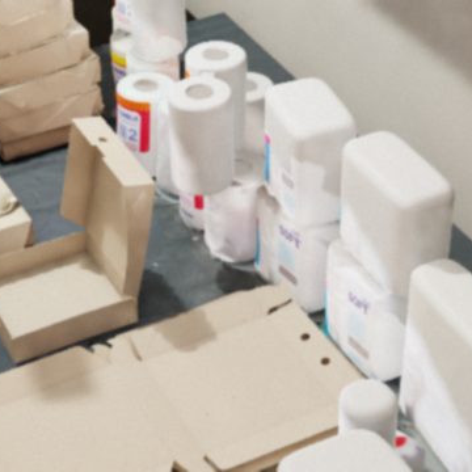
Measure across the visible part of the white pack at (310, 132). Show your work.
Real span ≈ 25.2 cm
Endpoints: (310, 78), (310, 225)
Span in pixels = 225 − 78 = 147 px
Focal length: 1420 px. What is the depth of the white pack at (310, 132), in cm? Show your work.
Depth = focal length × real span ÷ span in pixels = 1420 × 25.2 ÷ 147 = 243.4 cm
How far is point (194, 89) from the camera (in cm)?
249.1
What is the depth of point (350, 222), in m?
2.318
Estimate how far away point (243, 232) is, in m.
2.638
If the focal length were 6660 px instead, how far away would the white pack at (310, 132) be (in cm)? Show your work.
Depth = focal length × real span ÷ span in pixels = 6660 × 25.2 ÷ 147 = 1141.7 cm
